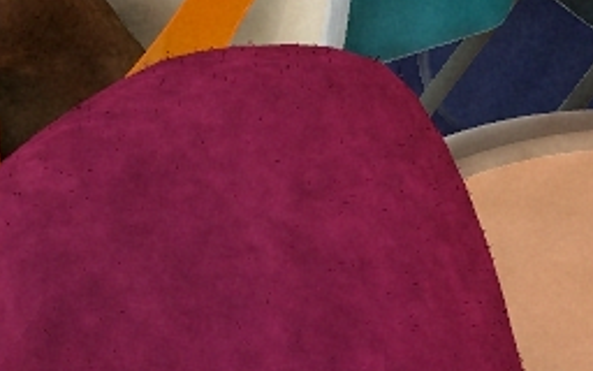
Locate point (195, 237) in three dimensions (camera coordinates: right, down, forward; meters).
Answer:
(-0.006, 0.003, 0.077)

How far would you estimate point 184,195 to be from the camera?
0.08 meters

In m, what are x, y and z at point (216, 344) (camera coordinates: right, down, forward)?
(-0.005, 0.009, 0.074)

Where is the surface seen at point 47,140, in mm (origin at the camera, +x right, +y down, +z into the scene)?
(-16, -3, 83)

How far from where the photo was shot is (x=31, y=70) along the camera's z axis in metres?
0.17

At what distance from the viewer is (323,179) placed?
0.263ft

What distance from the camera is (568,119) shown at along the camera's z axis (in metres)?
0.16

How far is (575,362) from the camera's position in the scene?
0.22 m

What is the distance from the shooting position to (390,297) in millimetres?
78

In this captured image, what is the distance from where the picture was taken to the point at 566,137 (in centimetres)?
15.4

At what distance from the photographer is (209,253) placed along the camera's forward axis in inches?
3.02

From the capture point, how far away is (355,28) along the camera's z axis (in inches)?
5.68
